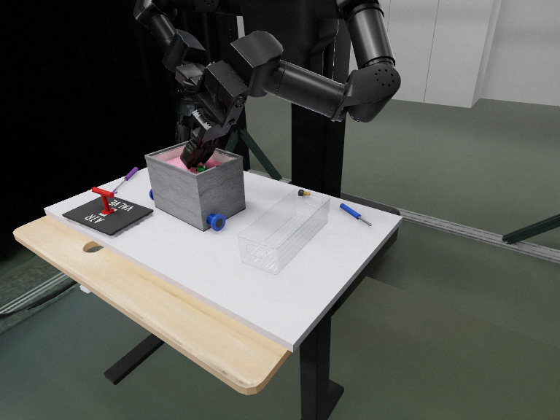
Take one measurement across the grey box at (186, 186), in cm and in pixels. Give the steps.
True size ≈ 24.9 cm
Edges: (150, 189), (244, 183)
Apparent size = √((244 − 150)² + (189 − 183)²) = 94 px
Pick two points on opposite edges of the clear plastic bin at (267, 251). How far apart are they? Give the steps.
True size ≈ 11.8 cm
Edges: (266, 210), (304, 247)
Apparent size = √((304 − 266)² + (247 − 210)²) = 53 px
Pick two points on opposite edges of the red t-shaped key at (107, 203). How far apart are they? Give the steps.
True size ≈ 6.7 cm
Edges: (101, 188), (111, 212)
Apparent size = √((111 − 101)² + (212 − 188)²) = 26 px
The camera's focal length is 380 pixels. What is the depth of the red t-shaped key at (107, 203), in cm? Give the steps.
Distance from the camera = focal length × true size / apparent size = 380 × 6.7 / 26 = 97.9 cm
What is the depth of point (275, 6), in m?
1.027
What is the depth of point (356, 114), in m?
0.862
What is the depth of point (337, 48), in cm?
123.7
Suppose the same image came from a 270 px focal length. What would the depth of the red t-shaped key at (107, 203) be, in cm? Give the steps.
Distance from the camera = focal length × true size / apparent size = 270 × 6.7 / 26 = 69.6 cm
